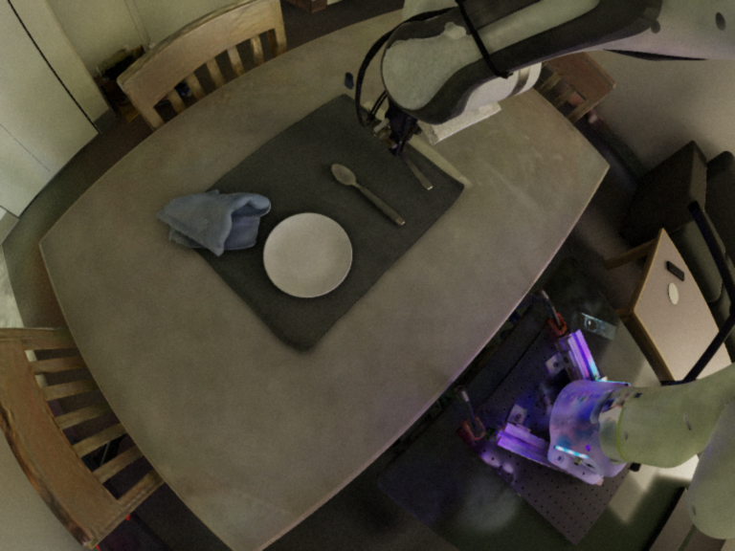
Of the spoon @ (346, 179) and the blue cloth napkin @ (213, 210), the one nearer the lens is the blue cloth napkin.
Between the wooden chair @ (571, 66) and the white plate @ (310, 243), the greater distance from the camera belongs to the wooden chair.
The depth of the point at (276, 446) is 44 centimetres.
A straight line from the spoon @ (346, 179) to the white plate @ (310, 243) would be 14 centimetres long.
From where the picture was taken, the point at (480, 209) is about 59 centimetres away.
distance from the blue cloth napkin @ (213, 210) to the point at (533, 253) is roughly 58 centimetres
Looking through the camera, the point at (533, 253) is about 58 centimetres away.
